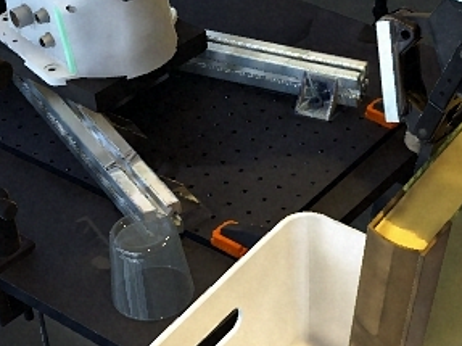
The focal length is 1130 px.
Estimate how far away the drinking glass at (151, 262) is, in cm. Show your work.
Actual size ≈ 10.1 cm
Opposite edges: (149, 210), (154, 320)
Size in the image = √((154 − 149)² + (320 − 210)²) = 110 px
Distance = focal length × actual size / size in the image = 1130 × 10.1 / 110 = 103.8 cm
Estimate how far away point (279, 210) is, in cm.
114.8
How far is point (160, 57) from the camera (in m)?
1.238
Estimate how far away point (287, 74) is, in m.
1.292
